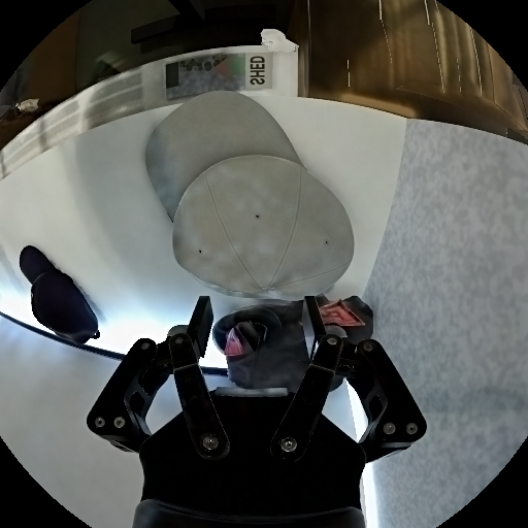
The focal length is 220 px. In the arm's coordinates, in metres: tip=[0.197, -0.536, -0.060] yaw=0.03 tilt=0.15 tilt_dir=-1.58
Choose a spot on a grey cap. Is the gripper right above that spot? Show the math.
Grey cap: at (302, 232)
Spot straight below the gripper: (258, 277)
Gap right in the image ≈ 0.034 m
Gap up in the image ≈ 0.033 m
Image right, in the arm's axes = (cos(yaw), sin(yaw)) = (cos(0.03), sin(0.03)) = (1.000, 0.030)
Image up, in the arm's axes = (-sin(yaw), cos(yaw)) = (-0.030, 1.000)
Move = gap right × image right + gap up × image up = 0.034 × (1.000, 0.030) + 0.033 × (-0.030, 1.000) = (0.033, 0.034) m
New position = tip + move = (0.197, -0.536) + (0.033, 0.034) = (0.230, -0.502) m
Distance to move = √(0.033² + 0.034²) = 0.047 m
Lined up (within 0.02 m)? 0.047 ≥ 0.02, so no
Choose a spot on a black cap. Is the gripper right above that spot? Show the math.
Black cap: at (72, 325)
Spot straight below the gripper: (258, 277)
Gap right in the image ≈ -0.371 m
Gap up in the image ≈ -0.163 m
Image right, in the arm's axes = (cos(yaw), sin(yaw)) = (cos(0.03), sin(0.03)) = (1.000, 0.030)
Image up, in the arm's axes = (-sin(yaw), cos(yaw)) = (-0.030, 1.000)
Move = gap right × image right + gap up × image up = -0.371 × (1.000, 0.030) + (-0.163) × (-0.030, 1.000) = (-0.366, -0.174) m
New position = tip + move = (0.197, -0.536) + (-0.366, -0.174) = (-0.169, -0.710) m
Distance to move = √((-0.366)² + (-0.174)²) = 0.405 m
Lined up (within 0.02 m)? 0.405 ≥ 0.02, so no
